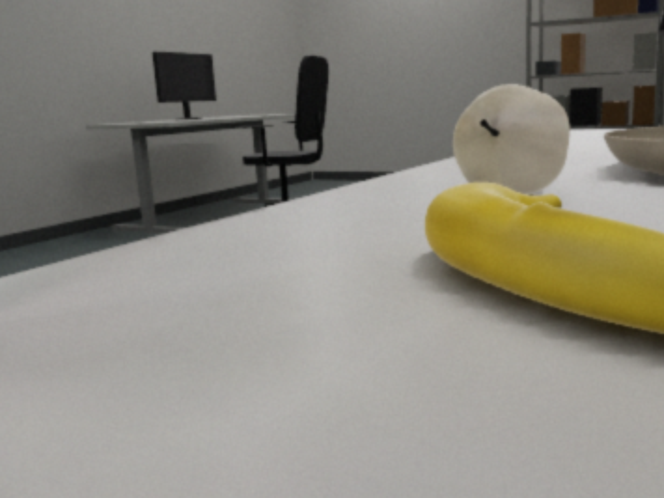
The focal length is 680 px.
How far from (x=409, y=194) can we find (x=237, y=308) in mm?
275

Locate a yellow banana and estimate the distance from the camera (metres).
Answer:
(502, 224), 0.220 metres

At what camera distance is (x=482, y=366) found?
17.4 centimetres

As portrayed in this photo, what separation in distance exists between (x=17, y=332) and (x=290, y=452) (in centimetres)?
13.1

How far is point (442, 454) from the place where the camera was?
5.23 inches

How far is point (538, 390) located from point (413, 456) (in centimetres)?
4.2

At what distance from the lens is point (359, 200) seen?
1.572 ft

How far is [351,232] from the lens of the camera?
0.365m

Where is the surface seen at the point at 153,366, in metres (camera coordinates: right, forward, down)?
(-0.049, 0.191, 0.033)

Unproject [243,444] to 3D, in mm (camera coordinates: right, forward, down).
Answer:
(-18, 143, 41)

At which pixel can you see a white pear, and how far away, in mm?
(521, 157), 398 mm

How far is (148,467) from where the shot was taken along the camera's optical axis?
137mm

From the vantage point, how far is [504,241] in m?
0.216

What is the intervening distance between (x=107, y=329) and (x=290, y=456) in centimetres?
11.2

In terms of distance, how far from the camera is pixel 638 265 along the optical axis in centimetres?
17.5

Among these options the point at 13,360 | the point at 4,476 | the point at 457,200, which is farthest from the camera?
the point at 457,200

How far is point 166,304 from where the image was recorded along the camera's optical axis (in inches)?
9.85

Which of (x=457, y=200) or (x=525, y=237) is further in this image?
(x=457, y=200)

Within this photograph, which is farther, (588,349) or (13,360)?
(13,360)
